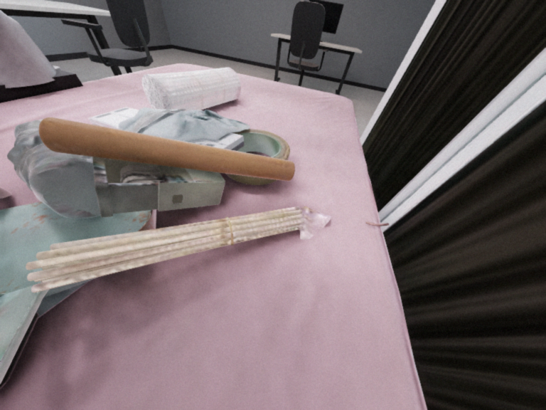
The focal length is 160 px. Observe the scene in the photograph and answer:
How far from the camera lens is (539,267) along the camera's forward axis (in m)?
0.235

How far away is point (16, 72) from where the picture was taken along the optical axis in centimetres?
30.3

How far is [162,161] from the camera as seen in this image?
152mm

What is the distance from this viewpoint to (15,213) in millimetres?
163

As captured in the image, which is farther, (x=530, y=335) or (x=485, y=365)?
(x=485, y=365)

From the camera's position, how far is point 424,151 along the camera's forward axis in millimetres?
745

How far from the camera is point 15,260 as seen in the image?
13.6 centimetres

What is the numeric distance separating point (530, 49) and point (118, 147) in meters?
1.025

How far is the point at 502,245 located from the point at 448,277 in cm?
11.4

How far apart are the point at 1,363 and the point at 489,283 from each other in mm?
558

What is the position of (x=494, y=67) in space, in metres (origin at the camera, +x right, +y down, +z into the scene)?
(0.746, -0.461, 0.537)

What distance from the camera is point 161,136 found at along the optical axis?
0.676 feet

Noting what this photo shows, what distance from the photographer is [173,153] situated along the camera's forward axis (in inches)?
5.90

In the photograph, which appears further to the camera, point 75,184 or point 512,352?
point 512,352

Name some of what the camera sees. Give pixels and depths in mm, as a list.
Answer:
- brown wooden rolling pin (161, 150): 146 mm

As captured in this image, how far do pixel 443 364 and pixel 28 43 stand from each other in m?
1.116

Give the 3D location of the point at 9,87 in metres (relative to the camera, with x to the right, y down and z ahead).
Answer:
(-0.502, -0.223, 0.304)

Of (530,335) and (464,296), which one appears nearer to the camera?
(530,335)
